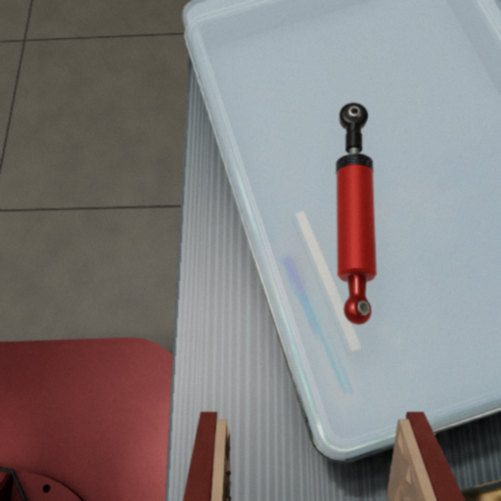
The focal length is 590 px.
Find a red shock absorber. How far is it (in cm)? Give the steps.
Pixel: (362, 236)
Edges: (336, 213), (374, 213)
Span in pixels = 374 − 336 = 38 px
Physical span ≈ 1.1 cm
Distance = focal length × physical span ÷ span in pixels = 590 × 1.1 ÷ 38 = 17.1 cm
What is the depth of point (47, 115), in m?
1.165
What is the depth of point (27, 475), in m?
0.680
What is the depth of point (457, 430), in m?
0.199
